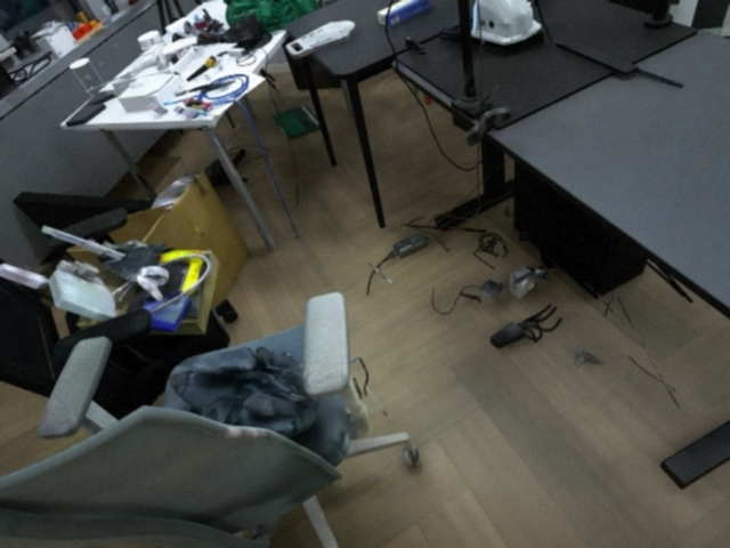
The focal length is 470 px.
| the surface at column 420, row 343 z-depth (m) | 1.77 |
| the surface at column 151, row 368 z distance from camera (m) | 1.35 |
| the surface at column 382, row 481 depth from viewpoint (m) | 1.47 |
